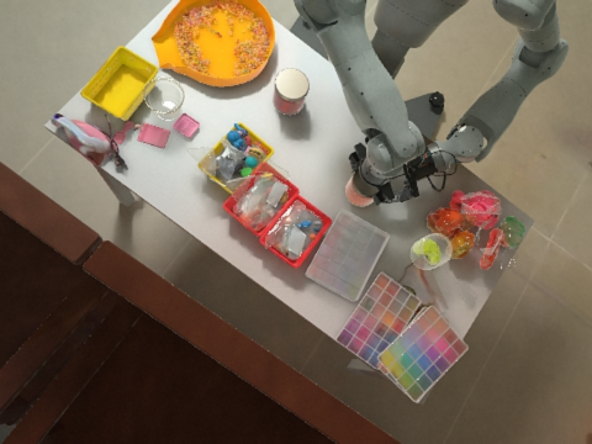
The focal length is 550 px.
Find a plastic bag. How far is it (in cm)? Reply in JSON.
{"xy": [281, 231], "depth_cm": 131.4}
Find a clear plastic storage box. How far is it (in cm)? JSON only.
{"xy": [347, 247], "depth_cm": 136.5}
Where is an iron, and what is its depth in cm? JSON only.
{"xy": [94, 152], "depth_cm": 128.2}
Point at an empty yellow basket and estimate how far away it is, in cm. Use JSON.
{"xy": [115, 83], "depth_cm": 135.7}
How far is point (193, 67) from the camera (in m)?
1.403
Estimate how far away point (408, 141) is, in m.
1.056
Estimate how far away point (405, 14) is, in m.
1.314
